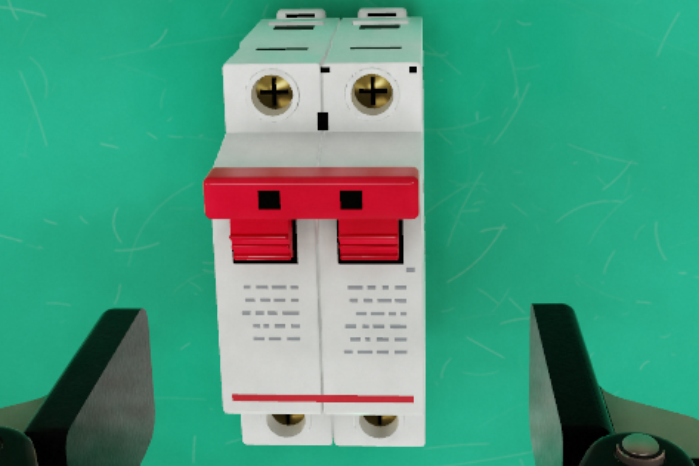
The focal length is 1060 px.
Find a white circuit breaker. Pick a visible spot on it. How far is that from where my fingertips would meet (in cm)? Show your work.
Where the fingertips would meet: at (340, 351), depth ~ 16.6 cm
White circuit breaker: at (294, 249), depth ~ 17.9 cm
Forward = object depth - fingertip depth = 17.9 - 16.6 = 1.3 cm
Right of the fingertips ~ -0.8 cm
Down from the fingertips ~ -1.4 cm
Straight-line distance = sqrt(forward**2 + right**2 + down**2) = sqrt(1.3**2 + (-0.8)**2 + (-1.4)**2) = 2.1 cm
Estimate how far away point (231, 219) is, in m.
0.174
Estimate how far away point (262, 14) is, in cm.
23.6
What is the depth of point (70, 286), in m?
0.254
